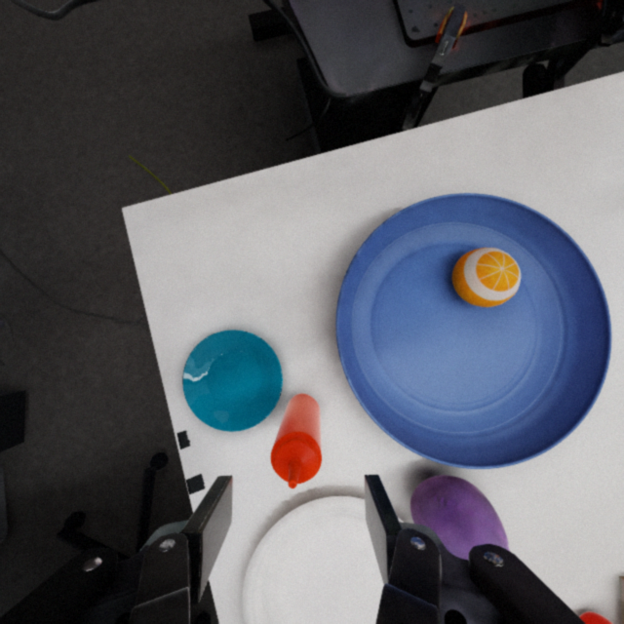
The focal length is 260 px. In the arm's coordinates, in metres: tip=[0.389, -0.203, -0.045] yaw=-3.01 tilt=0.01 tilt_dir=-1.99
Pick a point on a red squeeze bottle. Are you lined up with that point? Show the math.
Red squeeze bottle: at (300, 425)
Spot straight below the gripper: (303, 445)
Error right in the image ≈ -0.002 m
Error up in the image ≈ 0.007 m
Image right, in the arm's axes = (cos(yaw), sin(yaw)) = (cos(-3.01), sin(-3.01)) = (-0.991, -0.131)
Image up, in the arm's axes = (-sin(yaw), cos(yaw)) = (0.131, -0.991)
Move = error right * image right + error up * image up = -0.002 * (-0.991, -0.131) + 0.007 * (0.131, -0.991) = (0.003, -0.007) m
Goal = tip + move = (0.389, -0.203) + (0.003, -0.007) = (0.392, -0.210) m
Length of the move = sqrt(0.003^2 + (-0.007)^2) = 0.008 m
Lined up (within 0.02 m)? 0.008 < 0.02, so yes
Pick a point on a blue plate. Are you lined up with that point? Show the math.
Blue plate: at (539, 367)
Spot straight below the gripper: (303, 445)
Error right in the image ≈ 0.237 m
Error up in the image ≈ 0.039 m
Image right, in the arm's axes = (cos(yaw), sin(yaw)) = (cos(-3.01), sin(-3.01)) = (-0.991, -0.131)
Image up, in the arm's axes = (-sin(yaw), cos(yaw)) = (0.131, -0.991)
Move = error right * image right + error up * image up = 0.237 * (-0.991, -0.131) + 0.039 * (0.131, -0.991) = (-0.230, -0.070) m
Goal = tip + move = (0.389, -0.203) + (-0.230, -0.070) = (0.159, -0.273) m
Length of the move = sqrt((-0.230)^2 + (-0.070)^2) = 0.240 m
Lined up (within 0.02 m)? 0.240 >= 0.02, so no
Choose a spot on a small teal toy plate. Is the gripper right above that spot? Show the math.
Small teal toy plate: at (224, 373)
Spot straight below the gripper: (303, 445)
Error right in the image ≈ -0.083 m
Error up in the image ≈ 0.032 m
Image right, in the arm's axes = (cos(yaw), sin(yaw)) = (cos(-3.01), sin(-3.01)) = (-0.991, -0.131)
Image up, in the arm's axes = (-sin(yaw), cos(yaw)) = (0.131, -0.991)
Move = error right * image right + error up * image up = -0.083 * (-0.991, -0.131) + 0.032 * (0.131, -0.991) = (0.086, -0.021) m
Goal = tip + move = (0.389, -0.203) + (0.086, -0.021) = (0.475, -0.224) m
Length of the move = sqrt(0.086^2 + (-0.021)^2) = 0.089 m
Lined up (within 0.02 m)? 0.089 >= 0.02, so no
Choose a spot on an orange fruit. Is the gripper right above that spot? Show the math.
Orange fruit: at (490, 286)
Spot straight below the gripper: (303, 445)
Error right in the image ≈ 0.166 m
Error up in the image ≈ 0.115 m
Image right, in the arm's axes = (cos(yaw), sin(yaw)) = (cos(-3.01), sin(-3.01)) = (-0.991, -0.131)
Image up, in the arm's axes = (-sin(yaw), cos(yaw)) = (0.131, -0.991)
Move = error right * image right + error up * image up = 0.166 * (-0.991, -0.131) + 0.115 * (0.131, -0.991) = (-0.149, -0.136) m
Goal = tip + move = (0.389, -0.203) + (-0.149, -0.136) = (0.240, -0.339) m
Length of the move = sqrt((-0.149)^2 + (-0.136)^2) = 0.202 m
Lined up (within 0.02 m)? 0.202 >= 0.02, so no
